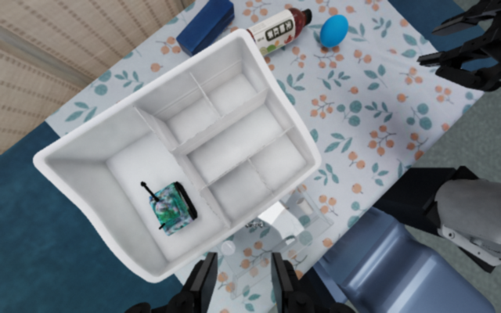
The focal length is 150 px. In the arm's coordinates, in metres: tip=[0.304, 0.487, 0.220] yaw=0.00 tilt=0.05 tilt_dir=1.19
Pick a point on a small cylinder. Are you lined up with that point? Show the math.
Small cylinder: at (304, 205)
Where the gripper would land: (246, 206)
Offset right in the image ≈ 0.109 m
Offset up in the image ≈ 0.007 m
Image right, in the arm's axes = (cos(yaw), sin(yaw)) = (cos(0.00), sin(0.00)) = (1.000, 0.000)
Image up, in the arm's axes = (-sin(yaw), cos(yaw)) = (0.000, 1.000)
Move = offset right × image right + offset up × image up = 0.109 × (1.000, 0.000) + 0.007 × (0.000, 1.000) = (0.109, 0.007) m
New position = tip + move = (0.304, 0.487) + (0.109, 0.007) = (0.413, 0.494) m
Length of the move = √(0.109² + 0.007²) = 0.109 m
Lined up (within 0.02 m)? 0.109 ≥ 0.02, so no
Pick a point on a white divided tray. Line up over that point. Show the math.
White divided tray: at (260, 99)
Where the gripper would land: (246, 206)
Offset right in the image ≈ 0.016 m
Offset up in the image ≈ 0.153 m
Image right, in the arm's axes = (cos(yaw), sin(yaw)) = (cos(0.00), sin(0.00)) = (1.000, 0.000)
Image up, in the arm's axes = (-sin(yaw), cos(yaw)) = (0.000, 1.000)
Move = offset right × image right + offset up × image up = 0.016 × (1.000, 0.000) + 0.153 × (0.000, 1.000) = (0.016, 0.153) m
New position = tip + move = (0.304, 0.487) + (0.016, 0.153) = (0.320, 0.640) m
Length of the move = √(0.016² + 0.153²) = 0.154 m
Lined up to begin with (within 0.02 m)? 0.154 ≥ 0.02, so no
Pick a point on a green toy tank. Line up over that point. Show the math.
Green toy tank: at (176, 199)
Where the gripper would land: (246, 206)
Offset right in the image ≈ -0.074 m
Offset up in the image ≈ 0.043 m
Image right, in the arm's axes = (cos(yaw), sin(yaw)) = (cos(0.00), sin(0.00)) = (1.000, 0.000)
Image up, in the arm's axes = (-sin(yaw), cos(yaw)) = (0.000, 1.000)
Move = offset right × image right + offset up × image up = -0.074 × (1.000, 0.000) + 0.043 × (0.000, 1.000) = (-0.074, 0.043) m
New position = tip + move = (0.304, 0.487) + (-0.074, 0.043) = (0.230, 0.530) m
Length of the move = √((-0.074)² + 0.043²) = 0.086 m
Lined up to begin with (within 0.02 m)? 0.086 ≥ 0.02, so no
